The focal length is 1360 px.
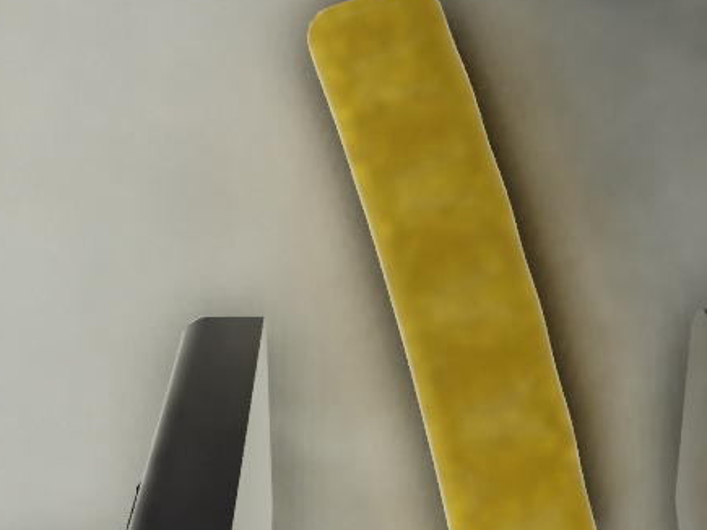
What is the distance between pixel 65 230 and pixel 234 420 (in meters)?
0.04

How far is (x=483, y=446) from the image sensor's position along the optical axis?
113 mm

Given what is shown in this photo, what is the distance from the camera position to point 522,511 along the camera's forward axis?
114mm

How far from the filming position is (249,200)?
126 millimetres

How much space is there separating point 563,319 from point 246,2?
0.04 meters

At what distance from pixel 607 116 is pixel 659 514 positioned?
0.04 meters

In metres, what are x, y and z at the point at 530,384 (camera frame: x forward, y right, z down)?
(0.114, 0.015, 0.010)

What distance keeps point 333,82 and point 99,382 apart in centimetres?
3.5

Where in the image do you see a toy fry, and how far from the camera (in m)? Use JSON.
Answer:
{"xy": [407, 72], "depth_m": 0.115}

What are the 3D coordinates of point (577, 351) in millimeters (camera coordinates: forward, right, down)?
(125, 21, 8)

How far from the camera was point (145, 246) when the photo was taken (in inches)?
4.96

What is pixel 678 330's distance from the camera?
0.410 ft

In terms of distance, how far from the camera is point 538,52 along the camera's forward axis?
0.13m

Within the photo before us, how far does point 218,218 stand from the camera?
126mm

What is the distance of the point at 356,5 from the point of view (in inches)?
4.56
